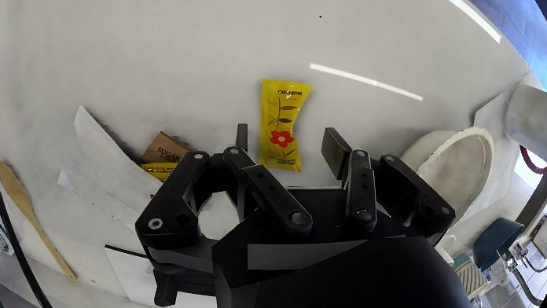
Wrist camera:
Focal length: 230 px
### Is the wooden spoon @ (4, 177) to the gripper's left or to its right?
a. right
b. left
b.

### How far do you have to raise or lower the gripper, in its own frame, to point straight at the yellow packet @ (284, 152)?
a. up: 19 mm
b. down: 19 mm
b.

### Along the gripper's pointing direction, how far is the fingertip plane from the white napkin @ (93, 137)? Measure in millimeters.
10 mm.

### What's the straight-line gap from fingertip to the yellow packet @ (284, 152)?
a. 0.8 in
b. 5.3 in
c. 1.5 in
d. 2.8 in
a.

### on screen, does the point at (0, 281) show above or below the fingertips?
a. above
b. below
b.

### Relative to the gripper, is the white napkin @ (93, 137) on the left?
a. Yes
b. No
a.

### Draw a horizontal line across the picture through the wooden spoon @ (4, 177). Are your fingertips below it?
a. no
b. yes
a.

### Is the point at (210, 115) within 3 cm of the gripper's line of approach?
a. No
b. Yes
a.

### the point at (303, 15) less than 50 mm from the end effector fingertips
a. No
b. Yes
a.

